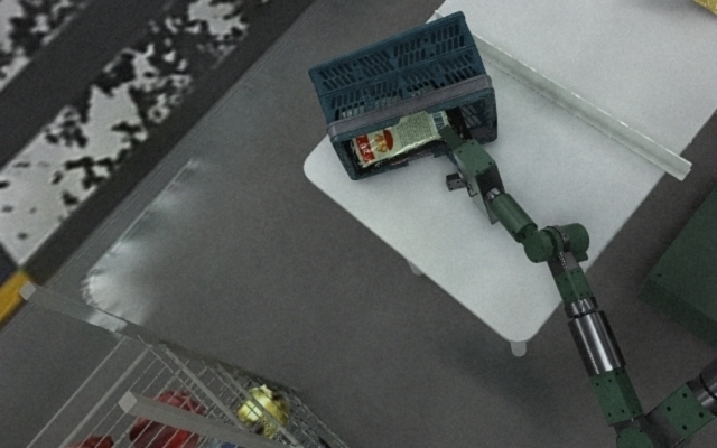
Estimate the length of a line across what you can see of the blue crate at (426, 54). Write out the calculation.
Real size ≈ 29.2 cm
Edge pixels: (327, 132), (485, 72)
Apparent size = √((485 - 327)² + (132 - 72)²) = 169 px
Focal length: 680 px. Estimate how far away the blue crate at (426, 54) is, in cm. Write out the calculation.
Depth = focal length · real size / apparent size = 680 · 29.2 / 169 = 117.5 cm
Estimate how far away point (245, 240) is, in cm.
226.3
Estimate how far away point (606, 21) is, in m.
1.369
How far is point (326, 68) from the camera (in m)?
1.246
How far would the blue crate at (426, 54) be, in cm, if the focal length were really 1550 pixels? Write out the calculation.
Depth = focal length · real size / apparent size = 1550 · 29.2 / 169 = 267.8 cm
